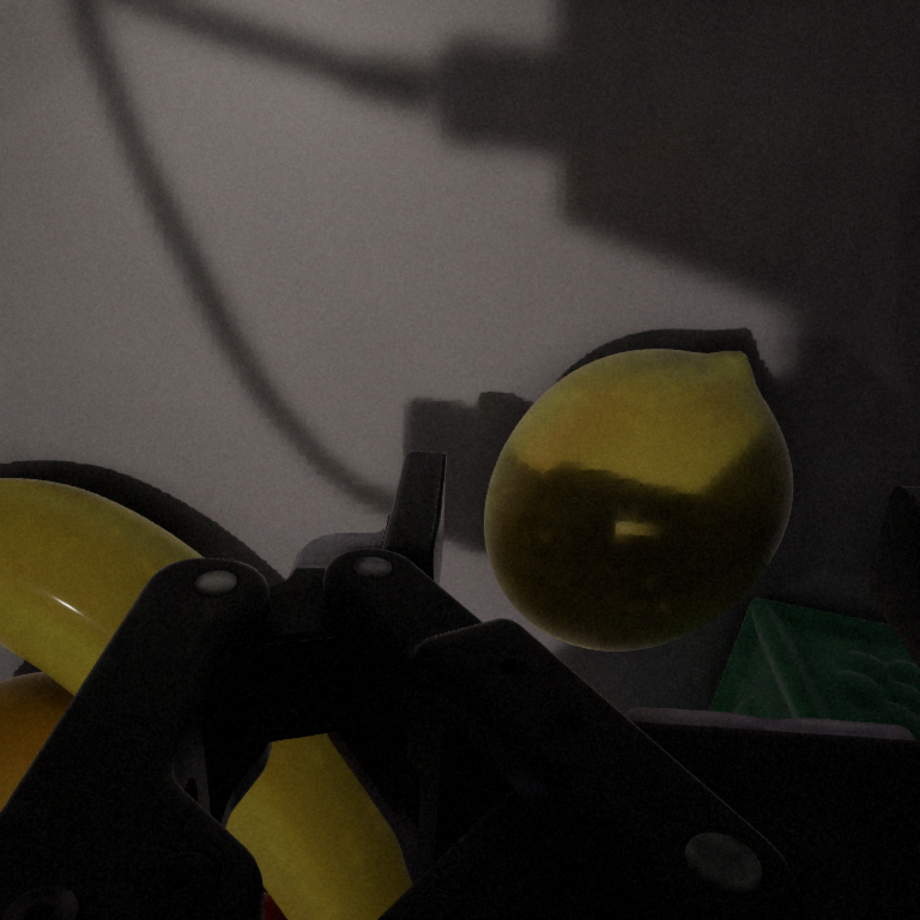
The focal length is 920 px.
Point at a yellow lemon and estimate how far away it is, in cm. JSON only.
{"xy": [598, 504], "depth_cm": 15.1}
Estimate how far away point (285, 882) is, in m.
0.210
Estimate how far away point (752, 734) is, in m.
0.094
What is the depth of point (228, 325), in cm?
19.4
